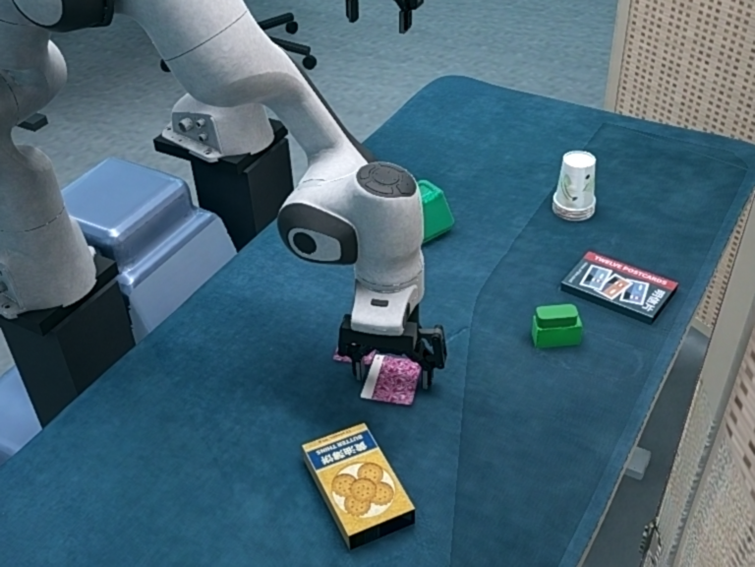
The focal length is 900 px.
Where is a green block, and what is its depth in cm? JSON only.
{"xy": [560, 322], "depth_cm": 127.9}
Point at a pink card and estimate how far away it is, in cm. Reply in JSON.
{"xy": [393, 389], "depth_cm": 124.8}
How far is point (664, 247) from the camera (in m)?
1.48
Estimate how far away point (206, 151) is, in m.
1.72
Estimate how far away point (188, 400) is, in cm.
125.3
